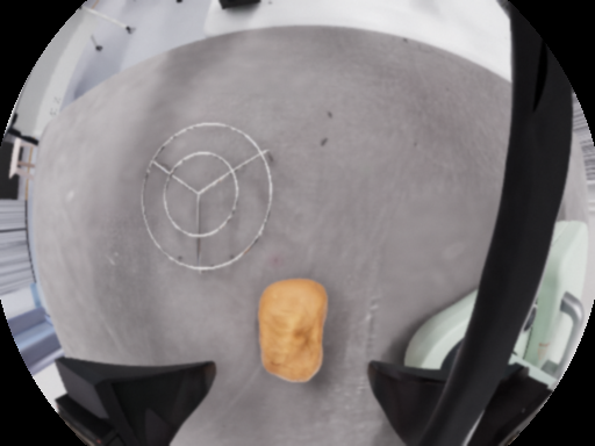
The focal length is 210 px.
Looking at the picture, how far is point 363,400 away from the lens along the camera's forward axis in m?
0.178

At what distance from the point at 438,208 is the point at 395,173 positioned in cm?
5.7

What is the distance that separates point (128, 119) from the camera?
16.6 cm

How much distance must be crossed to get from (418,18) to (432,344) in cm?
39.0

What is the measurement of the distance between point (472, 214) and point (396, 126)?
0.124 metres

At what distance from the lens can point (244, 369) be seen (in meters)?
0.176

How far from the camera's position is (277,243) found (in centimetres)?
17.1

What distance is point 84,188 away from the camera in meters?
0.168

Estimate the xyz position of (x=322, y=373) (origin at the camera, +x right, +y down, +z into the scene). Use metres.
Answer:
(0.025, 0.153, 0.176)

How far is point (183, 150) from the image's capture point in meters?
0.168

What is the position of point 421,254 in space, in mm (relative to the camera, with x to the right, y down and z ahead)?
(115, 30, 172)

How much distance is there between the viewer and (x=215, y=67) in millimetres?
165

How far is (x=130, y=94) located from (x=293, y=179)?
23.1 centimetres

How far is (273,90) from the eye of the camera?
0.546 feet

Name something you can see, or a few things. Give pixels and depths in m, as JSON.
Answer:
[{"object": "orange brown potato", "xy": [281, 322], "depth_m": 0.124}]
